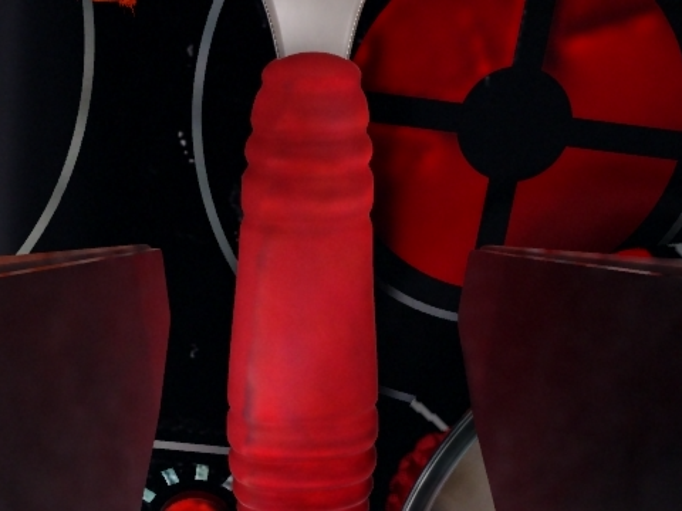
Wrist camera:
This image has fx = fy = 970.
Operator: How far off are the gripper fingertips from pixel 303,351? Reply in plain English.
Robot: The separation between the fingertips and pixel 303,351 measures 27 mm.
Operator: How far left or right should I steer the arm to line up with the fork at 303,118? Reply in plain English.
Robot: Relative to the jaws, the side-to-side position of the fork is 1 mm to the left.
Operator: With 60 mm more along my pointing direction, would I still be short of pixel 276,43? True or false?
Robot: false
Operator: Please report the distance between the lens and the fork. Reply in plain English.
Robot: Relative to the camera, the fork sits at a depth of 126 mm.
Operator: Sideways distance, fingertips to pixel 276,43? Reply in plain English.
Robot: Lining my fingers up with pixel 276,43 takes a sideways move of 5 mm to the left.
